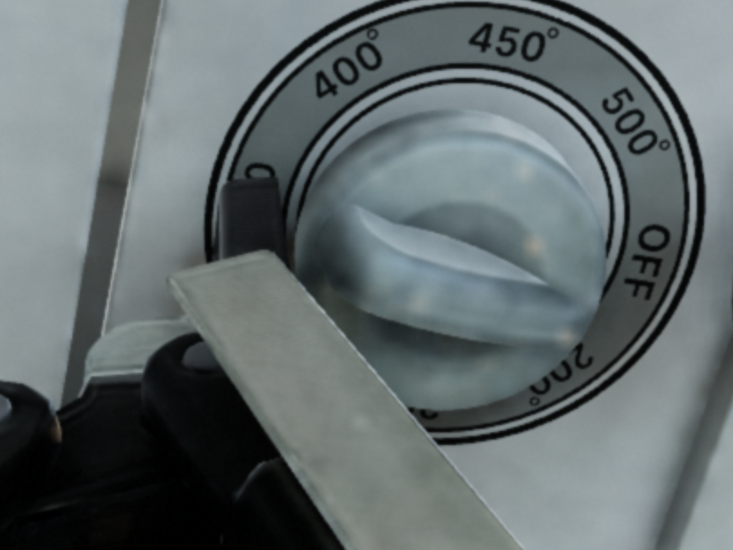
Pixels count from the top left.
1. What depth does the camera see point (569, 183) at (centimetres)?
~16.6 cm
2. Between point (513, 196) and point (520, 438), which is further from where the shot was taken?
Point (520, 438)
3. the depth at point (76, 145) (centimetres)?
~16.5 cm
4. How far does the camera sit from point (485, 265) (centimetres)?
~16.6 cm
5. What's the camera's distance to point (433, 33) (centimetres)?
~16.6 cm
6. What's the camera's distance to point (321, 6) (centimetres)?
~16.3 cm
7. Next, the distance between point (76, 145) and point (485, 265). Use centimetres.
~4.8 cm
